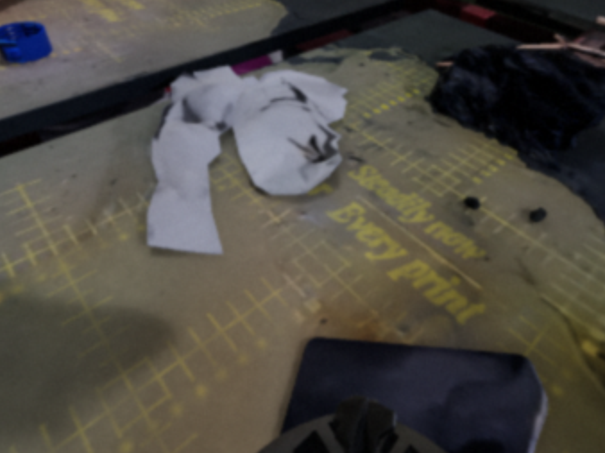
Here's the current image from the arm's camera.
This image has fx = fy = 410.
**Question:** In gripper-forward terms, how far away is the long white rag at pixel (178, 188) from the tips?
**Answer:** 0.134 m

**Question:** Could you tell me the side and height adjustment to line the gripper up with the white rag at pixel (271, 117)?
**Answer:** 0.061 m left, 0.112 m up

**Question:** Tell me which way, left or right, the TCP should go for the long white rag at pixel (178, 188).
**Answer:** left

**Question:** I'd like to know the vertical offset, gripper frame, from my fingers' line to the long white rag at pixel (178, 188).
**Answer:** 0.062 m up

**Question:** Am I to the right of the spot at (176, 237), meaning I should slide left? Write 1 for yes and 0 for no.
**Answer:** 1

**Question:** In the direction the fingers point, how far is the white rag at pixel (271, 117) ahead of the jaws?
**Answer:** 0.181 m

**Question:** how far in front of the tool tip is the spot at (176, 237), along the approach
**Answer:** 0.107 m

